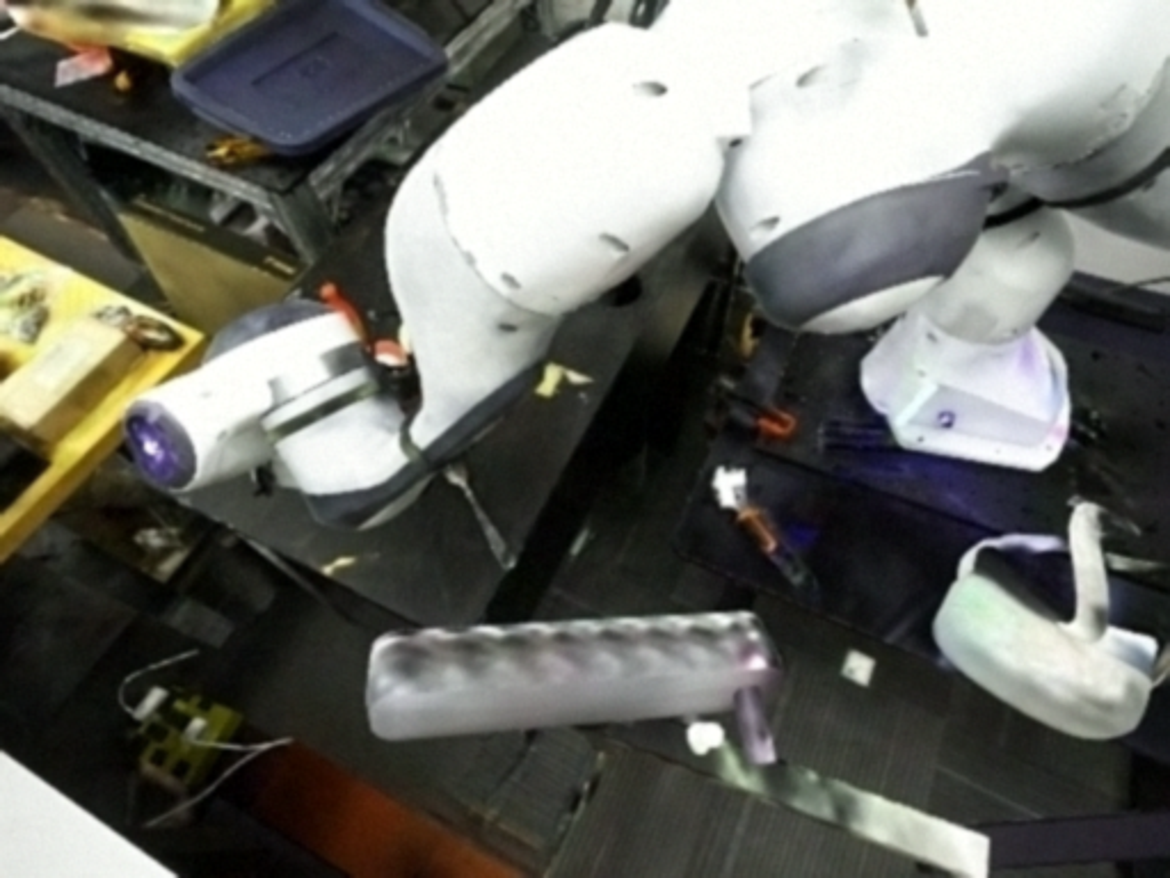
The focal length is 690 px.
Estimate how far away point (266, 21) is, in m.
1.071
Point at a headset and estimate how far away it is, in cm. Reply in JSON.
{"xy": [1109, 691], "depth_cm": 58.5}
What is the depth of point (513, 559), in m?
0.775
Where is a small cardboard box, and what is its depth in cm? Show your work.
Position in the image: (49, 380)
Endpoints: (42, 352), (94, 406)
Size in the image = √((94 - 42)² + (406 - 352)²) = 75 px
Physical size ≈ 9.4 cm
Depth = focal length · physical size / size in the image = 690 · 9.4 / 75 = 86.5 cm
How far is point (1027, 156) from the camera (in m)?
0.350
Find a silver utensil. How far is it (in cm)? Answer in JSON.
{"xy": [460, 474], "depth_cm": 83.1}
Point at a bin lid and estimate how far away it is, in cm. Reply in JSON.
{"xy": [318, 78], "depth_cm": 105.9}
